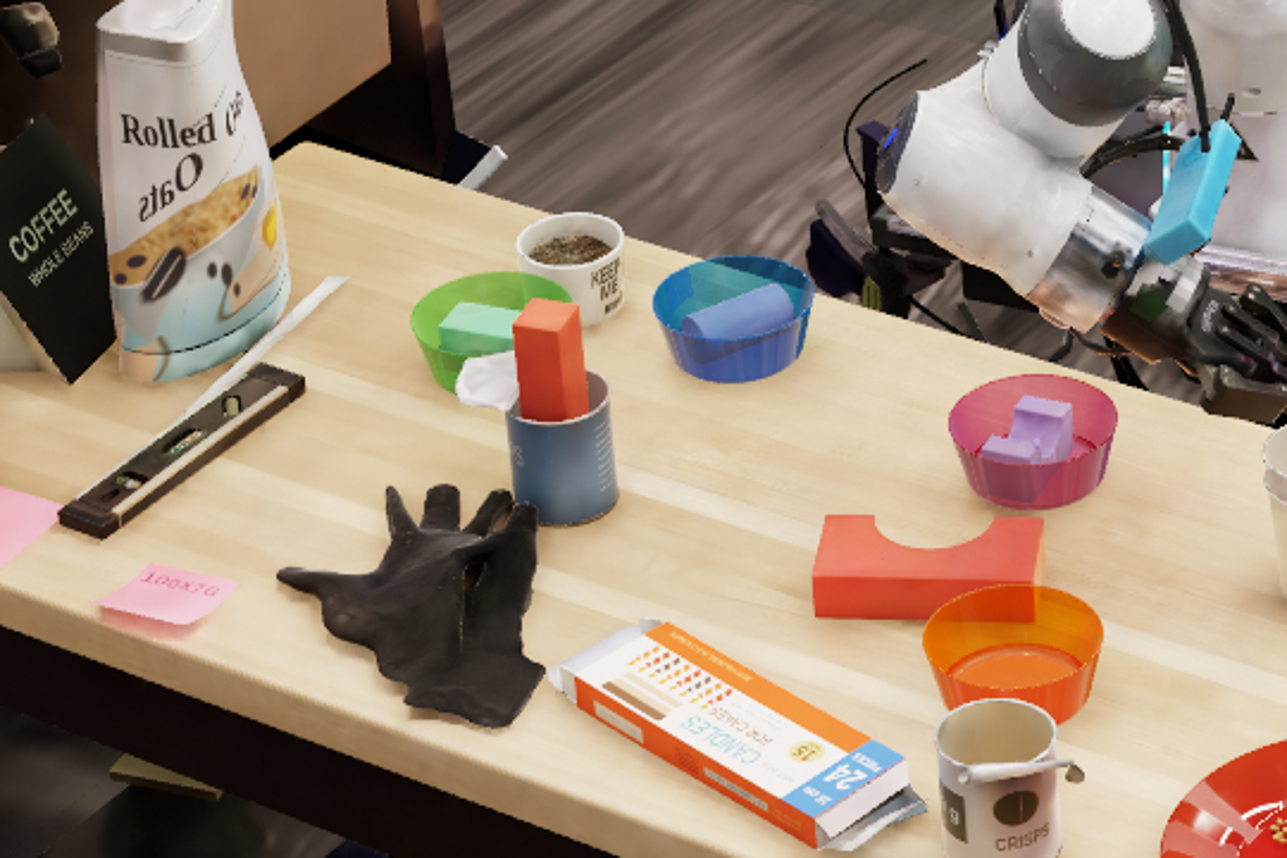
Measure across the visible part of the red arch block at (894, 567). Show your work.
Physical size ≈ 15.5 cm
Endpoints: (813, 567), (1043, 567)
Size in the image = 1043 - 813 = 230 px
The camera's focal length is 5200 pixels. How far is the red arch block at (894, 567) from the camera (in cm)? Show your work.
Depth = focal length * physical size / size in the image = 5200 * 15.5 / 230 = 350.4 cm
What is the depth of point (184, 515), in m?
3.67
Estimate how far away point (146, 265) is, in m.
3.79
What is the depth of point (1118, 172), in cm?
420.4
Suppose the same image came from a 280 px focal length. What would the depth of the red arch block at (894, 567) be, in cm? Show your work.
Depth = focal length * physical size / size in the image = 280 * 15.5 / 230 = 18.9 cm
